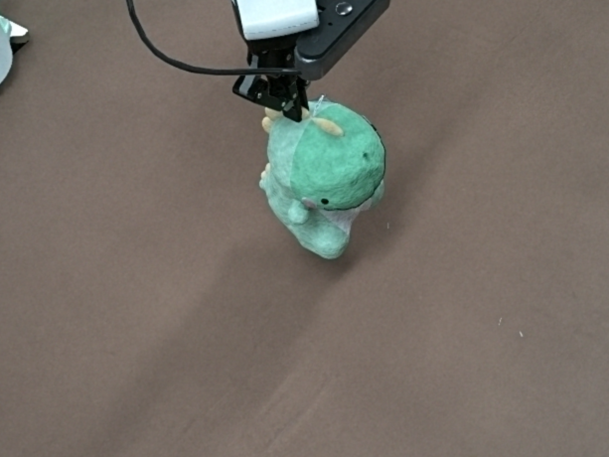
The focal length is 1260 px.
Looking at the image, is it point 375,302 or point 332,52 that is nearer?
point 332,52

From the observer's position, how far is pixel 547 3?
1624mm

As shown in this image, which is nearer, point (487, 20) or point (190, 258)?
point (190, 258)

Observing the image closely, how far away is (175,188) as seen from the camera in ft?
4.946

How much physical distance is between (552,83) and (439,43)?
0.158 m

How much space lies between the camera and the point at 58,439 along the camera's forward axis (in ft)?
4.339

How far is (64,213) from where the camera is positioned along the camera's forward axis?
150.3 cm

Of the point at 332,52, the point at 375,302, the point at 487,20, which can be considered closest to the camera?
the point at 332,52

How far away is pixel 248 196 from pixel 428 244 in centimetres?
22.5

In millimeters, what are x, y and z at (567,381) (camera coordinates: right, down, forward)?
(271, 158, 1297)

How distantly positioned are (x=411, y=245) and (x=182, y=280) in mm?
263

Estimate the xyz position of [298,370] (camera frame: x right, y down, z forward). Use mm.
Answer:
(-6, 150, 1340)

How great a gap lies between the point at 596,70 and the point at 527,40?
3.91 inches

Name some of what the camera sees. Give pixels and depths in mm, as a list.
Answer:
- green dinosaur plush (317,181): 1226 mm

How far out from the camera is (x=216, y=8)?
1.687 meters

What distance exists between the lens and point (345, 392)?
1.318 meters

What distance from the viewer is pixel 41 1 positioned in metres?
1.733

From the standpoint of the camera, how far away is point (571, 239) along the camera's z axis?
1.401m
